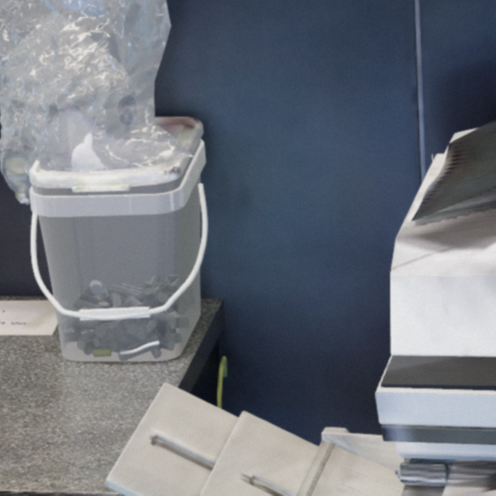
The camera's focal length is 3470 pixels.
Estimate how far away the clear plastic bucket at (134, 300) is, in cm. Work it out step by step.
True size ~ 21.8 cm
Edges: (31, 254), (205, 249)
Size in the image = sqrt((205 - 31)**2 + (254 - 249)**2) = 174 px
Distance from the camera = focal length * true size / size in the image = 3470 * 21.8 / 174 = 434.7 cm
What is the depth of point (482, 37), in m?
4.251
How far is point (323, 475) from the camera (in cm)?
390.1
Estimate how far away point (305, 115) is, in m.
4.337
